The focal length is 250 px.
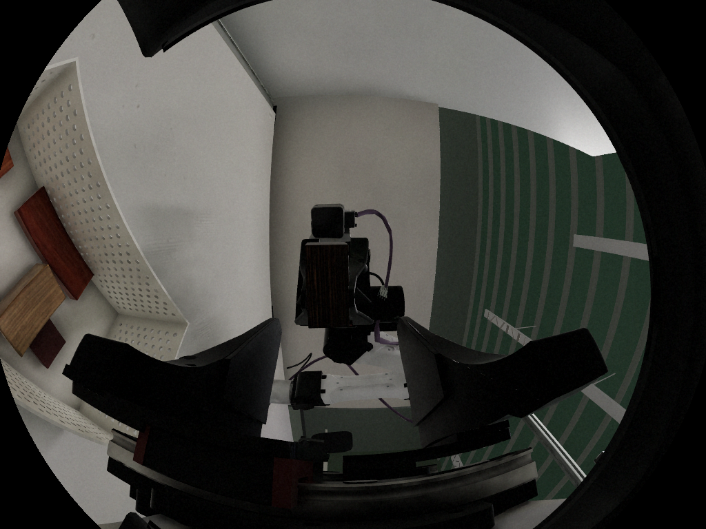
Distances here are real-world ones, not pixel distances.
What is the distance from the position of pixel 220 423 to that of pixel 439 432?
85 millimetres

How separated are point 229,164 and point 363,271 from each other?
1.144 feet

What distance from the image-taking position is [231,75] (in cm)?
34.4

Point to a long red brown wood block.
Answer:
(79,277)

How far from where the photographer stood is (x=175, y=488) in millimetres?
22

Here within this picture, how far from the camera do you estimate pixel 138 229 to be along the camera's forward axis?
20.4 centimetres

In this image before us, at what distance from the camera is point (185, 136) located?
0.264 meters

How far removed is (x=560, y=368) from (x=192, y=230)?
15.96 inches

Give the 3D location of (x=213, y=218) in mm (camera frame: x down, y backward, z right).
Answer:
(-79, -382, -240)

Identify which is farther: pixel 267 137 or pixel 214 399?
pixel 267 137

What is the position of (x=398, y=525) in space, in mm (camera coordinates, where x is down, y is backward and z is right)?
(33, -19, 6)

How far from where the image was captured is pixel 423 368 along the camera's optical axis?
0.099 meters

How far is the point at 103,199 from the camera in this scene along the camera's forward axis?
0.294 feet

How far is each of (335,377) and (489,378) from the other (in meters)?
0.535

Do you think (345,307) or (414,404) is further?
(345,307)

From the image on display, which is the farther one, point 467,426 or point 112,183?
point 112,183

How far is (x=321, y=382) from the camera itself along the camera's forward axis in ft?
1.711

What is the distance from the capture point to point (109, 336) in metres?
0.151

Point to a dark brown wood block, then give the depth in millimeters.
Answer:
(330, 296), 171 millimeters
